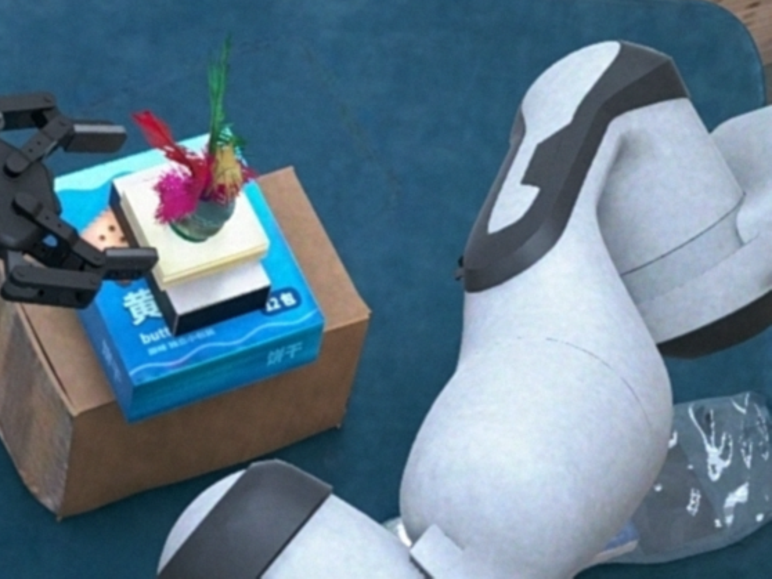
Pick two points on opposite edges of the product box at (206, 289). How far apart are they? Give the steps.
Actual span ≈ 7.4 cm
Edges: (157, 306), (265, 270)
Span in the image = √((265 - 157)² + (306 - 270)²) = 114 px
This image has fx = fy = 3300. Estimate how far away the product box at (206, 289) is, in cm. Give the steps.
Depth = focal length × actual span / span in the image = 3300 × 7.4 / 114 = 214.2 cm
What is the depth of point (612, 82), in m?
1.78
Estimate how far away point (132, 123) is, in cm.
248.0
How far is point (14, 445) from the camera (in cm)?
229.8
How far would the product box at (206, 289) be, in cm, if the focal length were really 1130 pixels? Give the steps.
Depth = focal length × actual span / span in the image = 1130 × 7.4 / 114 = 73.4 cm
